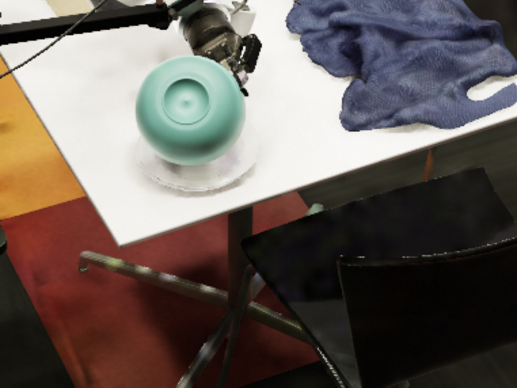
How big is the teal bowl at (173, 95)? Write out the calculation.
Real size: about 16.6 cm
Edge pixels: (134, 110), (245, 110)
Apparent size = 245 - 134 = 111 px
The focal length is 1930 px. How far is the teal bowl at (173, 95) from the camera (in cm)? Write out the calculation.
Distance from the camera = focal length * real size / apparent size = 1930 * 16.6 / 111 = 288.6 cm
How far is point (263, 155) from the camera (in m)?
3.022
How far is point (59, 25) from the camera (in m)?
2.447
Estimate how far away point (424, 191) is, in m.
3.369
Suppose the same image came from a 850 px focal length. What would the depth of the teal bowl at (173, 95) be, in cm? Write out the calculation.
Distance from the camera = focal length * real size / apparent size = 850 * 16.6 / 111 = 127.1 cm
